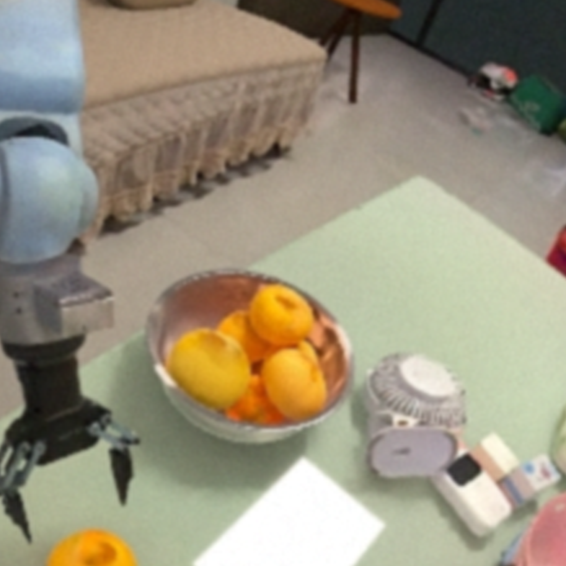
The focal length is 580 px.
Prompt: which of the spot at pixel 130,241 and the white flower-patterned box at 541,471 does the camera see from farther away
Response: The spot at pixel 130,241

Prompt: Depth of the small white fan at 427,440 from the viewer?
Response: 68.3 cm

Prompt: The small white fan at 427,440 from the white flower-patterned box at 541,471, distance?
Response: 20.1 cm

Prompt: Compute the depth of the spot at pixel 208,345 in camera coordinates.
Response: 64.9 cm

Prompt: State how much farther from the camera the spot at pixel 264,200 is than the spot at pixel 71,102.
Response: 145.6 cm

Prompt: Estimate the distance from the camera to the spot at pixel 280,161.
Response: 211.2 cm

